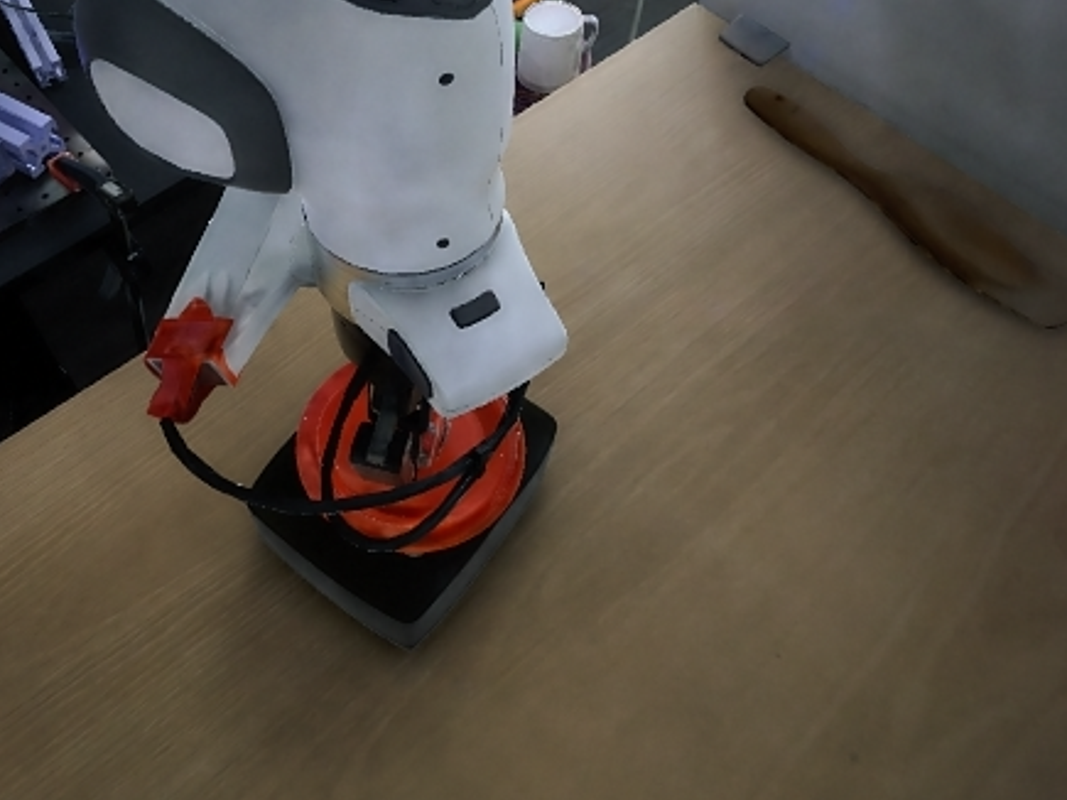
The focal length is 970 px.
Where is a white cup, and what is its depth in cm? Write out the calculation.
Pixel: (543, 52)
Edges: (529, 88), (570, 5)
Size in the image = sqrt((570 - 529)**2 + (88 - 5)**2) = 93 px
Physical size ~ 10.2 cm
Distance from the camera = focal length * physical size / size in the image = 970 * 10.2 / 93 = 106.4 cm
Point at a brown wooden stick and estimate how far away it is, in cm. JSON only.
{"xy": [1041, 300], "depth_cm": 78.3}
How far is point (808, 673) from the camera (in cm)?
61.5
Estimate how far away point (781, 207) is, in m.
0.846
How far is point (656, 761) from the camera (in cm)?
58.2
